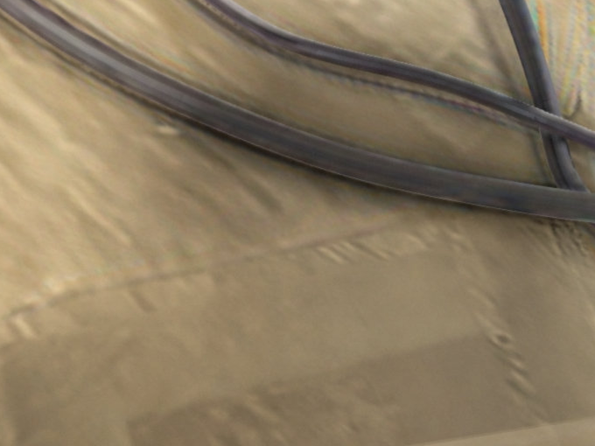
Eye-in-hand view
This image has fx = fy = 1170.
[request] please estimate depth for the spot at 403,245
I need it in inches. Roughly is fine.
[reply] 8
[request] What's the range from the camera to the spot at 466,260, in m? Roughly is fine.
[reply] 0.22
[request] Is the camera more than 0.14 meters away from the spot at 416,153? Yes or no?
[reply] yes
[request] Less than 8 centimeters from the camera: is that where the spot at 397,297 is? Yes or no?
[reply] no
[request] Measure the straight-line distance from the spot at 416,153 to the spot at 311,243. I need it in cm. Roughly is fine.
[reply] 3
